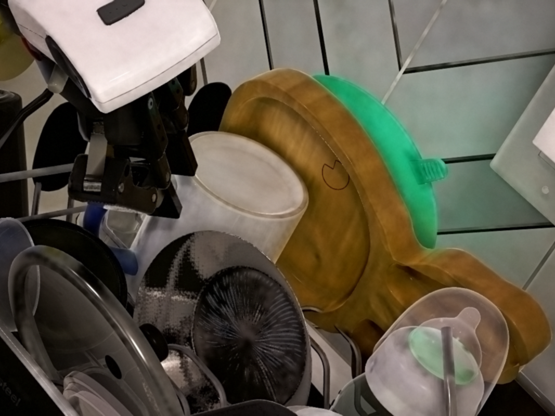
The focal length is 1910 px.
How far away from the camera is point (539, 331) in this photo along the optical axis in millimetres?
1041

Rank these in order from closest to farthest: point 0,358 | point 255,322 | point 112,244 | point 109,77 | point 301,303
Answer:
point 109,77
point 0,358
point 255,322
point 301,303
point 112,244

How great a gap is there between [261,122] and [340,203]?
0.072 metres

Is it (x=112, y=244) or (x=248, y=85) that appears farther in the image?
(x=112, y=244)

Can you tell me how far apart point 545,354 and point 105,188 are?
38.7 cm

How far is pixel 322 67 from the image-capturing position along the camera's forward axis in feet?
4.182

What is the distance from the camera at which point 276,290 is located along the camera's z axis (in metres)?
1.065

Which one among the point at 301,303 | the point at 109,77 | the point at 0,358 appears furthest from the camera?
the point at 301,303

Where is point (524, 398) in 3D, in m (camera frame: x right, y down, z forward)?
(0.148, 0.114, 1.147)

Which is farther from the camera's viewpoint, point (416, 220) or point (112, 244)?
point (112, 244)

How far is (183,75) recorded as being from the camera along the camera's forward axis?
39.79 inches

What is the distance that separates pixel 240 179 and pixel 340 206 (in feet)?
0.204

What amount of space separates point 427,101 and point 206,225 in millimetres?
206

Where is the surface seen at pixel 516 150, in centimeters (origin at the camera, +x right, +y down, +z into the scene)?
(14.8, -3.6, 118.7)

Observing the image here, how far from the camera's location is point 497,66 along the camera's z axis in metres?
1.192

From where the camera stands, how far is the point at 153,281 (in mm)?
1096

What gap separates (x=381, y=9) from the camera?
1.239m

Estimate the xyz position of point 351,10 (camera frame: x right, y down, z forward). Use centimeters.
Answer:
(4.8, -13.0, 125.3)

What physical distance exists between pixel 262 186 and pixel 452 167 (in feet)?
0.512

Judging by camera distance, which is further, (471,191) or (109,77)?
(471,191)

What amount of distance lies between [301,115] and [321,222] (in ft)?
0.229

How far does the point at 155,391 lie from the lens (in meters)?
0.921

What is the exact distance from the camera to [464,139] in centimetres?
121.6
